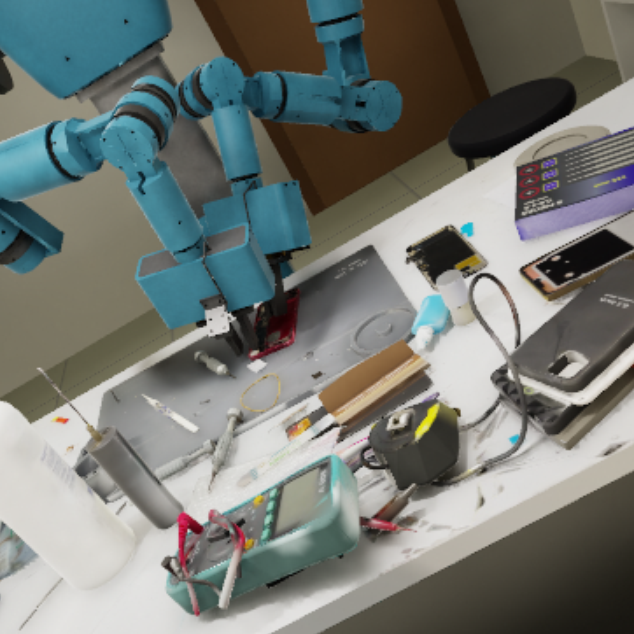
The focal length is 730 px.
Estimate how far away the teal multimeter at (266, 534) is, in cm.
60.7
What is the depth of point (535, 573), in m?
0.662
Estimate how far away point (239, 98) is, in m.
0.940
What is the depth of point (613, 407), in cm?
58.6
